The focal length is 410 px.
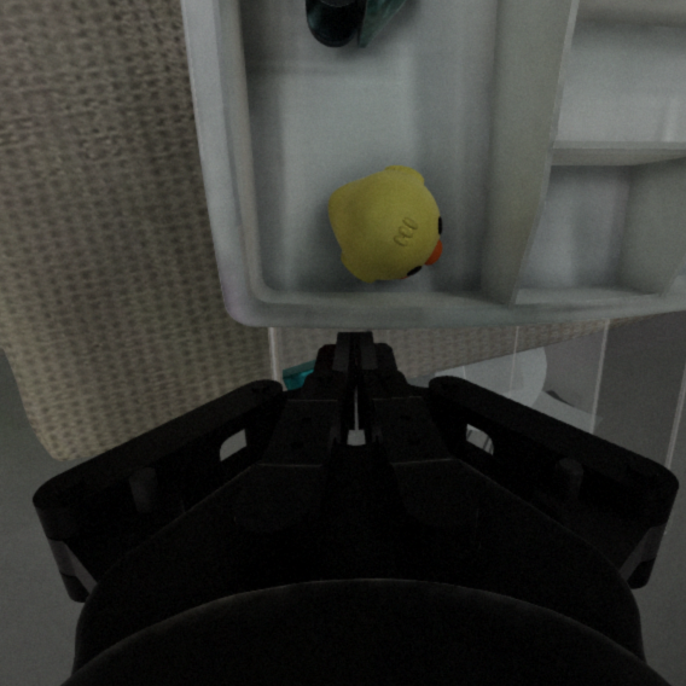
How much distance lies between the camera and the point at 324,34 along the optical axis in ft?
0.396

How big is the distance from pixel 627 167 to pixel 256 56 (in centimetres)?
13.7

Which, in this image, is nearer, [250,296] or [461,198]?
[250,296]

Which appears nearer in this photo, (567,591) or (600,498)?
(567,591)

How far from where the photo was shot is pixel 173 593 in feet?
0.204

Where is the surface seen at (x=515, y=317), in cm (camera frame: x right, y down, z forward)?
(5.9, -0.9, 13.7)

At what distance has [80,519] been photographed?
8.0cm

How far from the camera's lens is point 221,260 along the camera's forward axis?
11.1cm

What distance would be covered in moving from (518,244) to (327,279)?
64mm

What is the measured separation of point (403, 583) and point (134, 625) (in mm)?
45

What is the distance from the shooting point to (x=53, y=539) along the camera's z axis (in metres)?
0.081

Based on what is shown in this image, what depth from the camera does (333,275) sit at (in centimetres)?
14.7

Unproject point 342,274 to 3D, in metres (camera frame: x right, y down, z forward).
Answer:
(0.000, -0.025, 0.147)

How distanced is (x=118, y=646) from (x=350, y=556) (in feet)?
0.123

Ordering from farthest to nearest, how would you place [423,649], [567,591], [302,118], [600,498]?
[302,118]
[600,498]
[567,591]
[423,649]

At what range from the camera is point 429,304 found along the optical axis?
0.443 ft

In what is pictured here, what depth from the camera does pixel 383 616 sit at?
0.100ft
